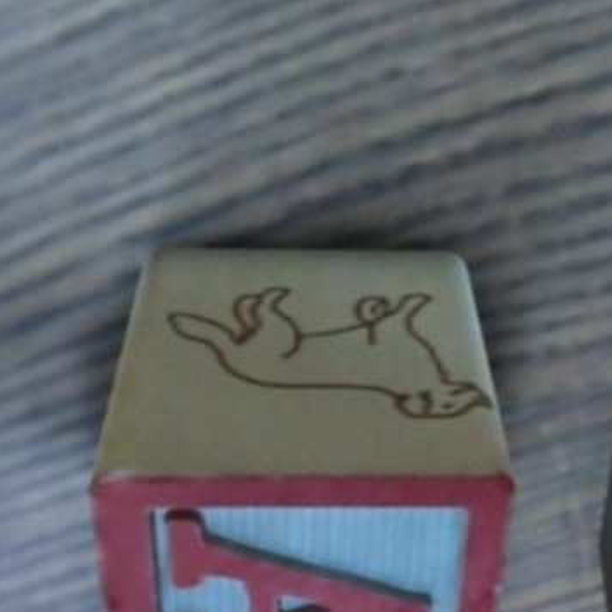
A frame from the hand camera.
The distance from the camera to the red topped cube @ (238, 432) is 8.0 cm.
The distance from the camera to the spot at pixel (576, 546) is 12.4 cm.
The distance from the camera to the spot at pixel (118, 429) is 8.1 cm.
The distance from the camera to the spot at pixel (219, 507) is 7.9 cm.
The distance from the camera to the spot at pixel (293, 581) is 8.3 cm.
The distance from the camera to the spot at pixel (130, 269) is 10.3 cm.
